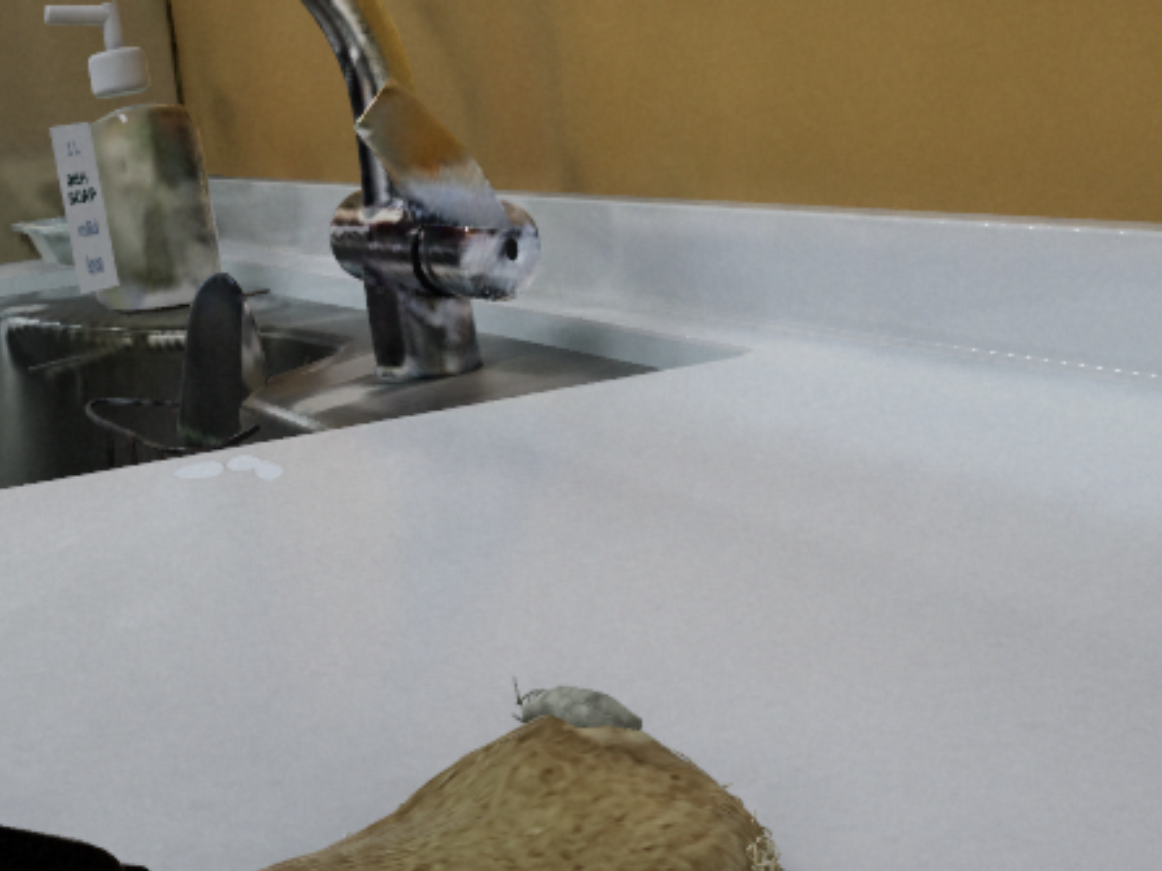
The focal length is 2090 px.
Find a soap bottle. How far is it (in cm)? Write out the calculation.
Pixel: (157, 201)
Edges: (120, 109), (157, 306)
Size in pixels = √((157 − 120)² + (306 − 109)²) = 200 px
Actual size ≈ 12.8 cm
Distance = focal length × actual size ÷ size in pixels = 2090 × 12.8 ÷ 200 = 133.8 cm
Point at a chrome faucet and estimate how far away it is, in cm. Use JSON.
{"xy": [432, 271], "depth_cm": 90.9}
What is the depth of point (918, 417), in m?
0.67
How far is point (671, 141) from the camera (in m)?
0.97
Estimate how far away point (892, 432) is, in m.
0.65
